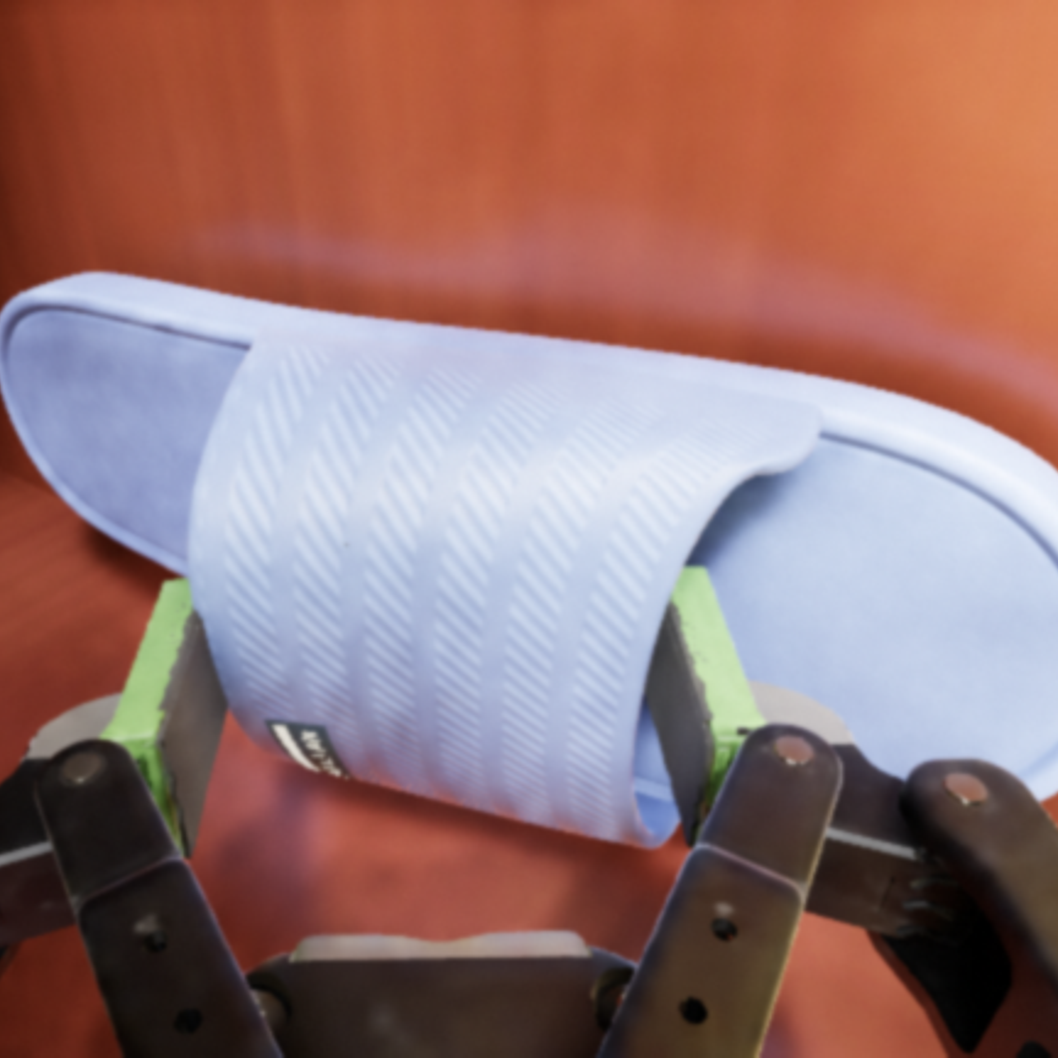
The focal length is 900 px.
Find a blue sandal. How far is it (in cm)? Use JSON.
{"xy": [429, 544], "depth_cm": 13.0}
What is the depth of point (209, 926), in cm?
8.8
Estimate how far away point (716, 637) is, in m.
0.133
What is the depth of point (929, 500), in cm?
12.7
